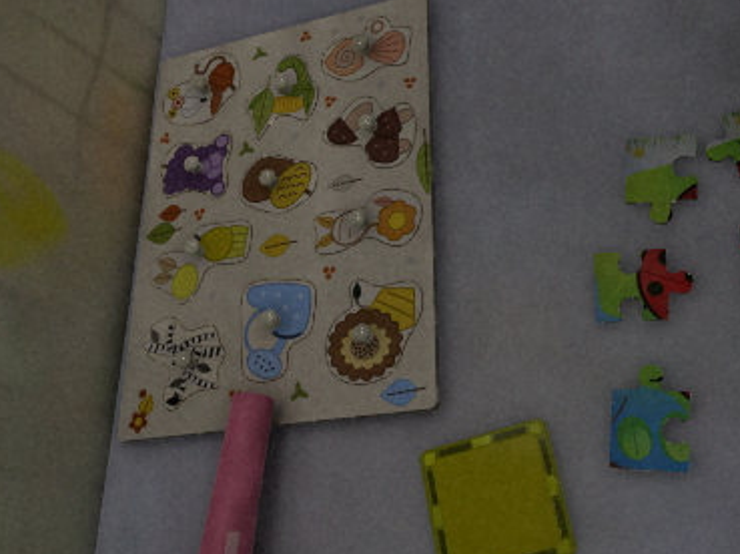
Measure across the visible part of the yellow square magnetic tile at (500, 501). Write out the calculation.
Actual span ≈ 7.5 cm
Endpoints: (429, 519), (561, 486)
Apparent span = √((561 − 429)² + (519 − 486)²) = 136 px
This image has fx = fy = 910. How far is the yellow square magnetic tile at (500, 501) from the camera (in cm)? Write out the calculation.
Depth = focal length × actual span / apparent span = 910 × 7.5 / 136 = 50.2 cm
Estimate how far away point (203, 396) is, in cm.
57.4
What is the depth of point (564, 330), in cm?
51.9
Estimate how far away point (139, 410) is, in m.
0.586
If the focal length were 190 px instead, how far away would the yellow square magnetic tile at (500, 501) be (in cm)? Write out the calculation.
Depth = focal length × actual span / apparent span = 190 × 7.5 / 136 = 10.5 cm
